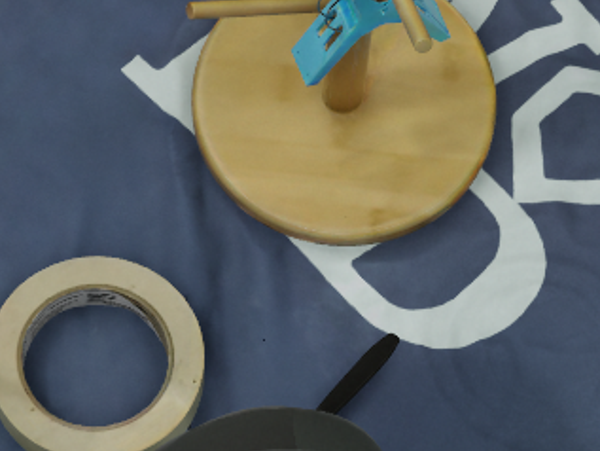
The point at (105, 0) sits 1.87 meters from the camera.
The point at (424, 133) sits 1.84 meters from the camera.
The black plastic spoon at (388, 343) sits 1.80 meters from the camera.
The point at (131, 112) sits 1.85 meters from the camera.
The turquoise plastic clip at (315, 63) sits 1.72 meters from the camera.
